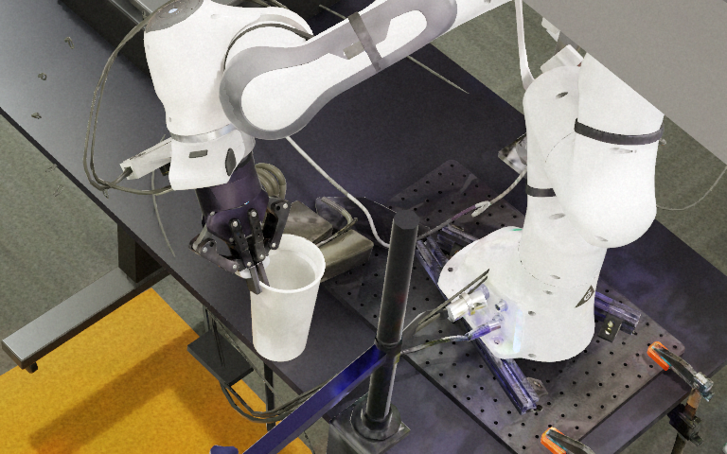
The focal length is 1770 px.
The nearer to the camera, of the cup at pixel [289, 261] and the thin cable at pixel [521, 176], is the cup.
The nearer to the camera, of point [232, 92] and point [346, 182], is point [232, 92].
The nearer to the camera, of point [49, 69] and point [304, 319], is point [304, 319].
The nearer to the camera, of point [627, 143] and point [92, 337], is point [627, 143].
